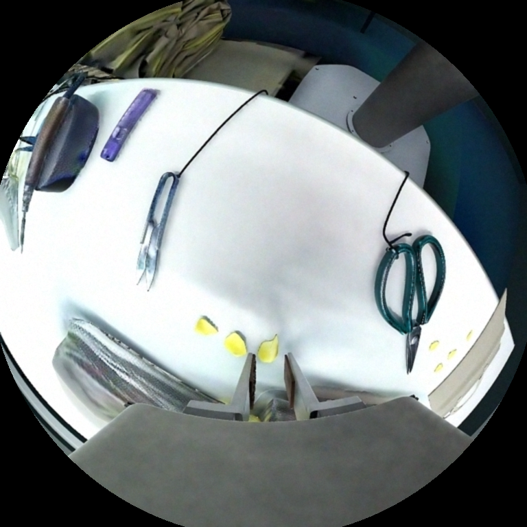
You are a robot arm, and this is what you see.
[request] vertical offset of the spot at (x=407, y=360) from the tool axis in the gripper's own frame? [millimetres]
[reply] Down: 26 mm.
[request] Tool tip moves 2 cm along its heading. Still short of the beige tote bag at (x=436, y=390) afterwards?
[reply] Yes.
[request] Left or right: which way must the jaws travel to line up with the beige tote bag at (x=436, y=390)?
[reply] Right.
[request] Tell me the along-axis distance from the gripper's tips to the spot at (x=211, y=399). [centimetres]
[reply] Around 2.7 cm.
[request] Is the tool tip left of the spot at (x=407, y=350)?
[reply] Yes.
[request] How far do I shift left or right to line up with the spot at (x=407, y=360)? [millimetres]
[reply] Right: 169 mm.
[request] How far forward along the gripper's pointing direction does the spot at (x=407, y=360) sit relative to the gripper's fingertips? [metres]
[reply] Around 0.013 m.
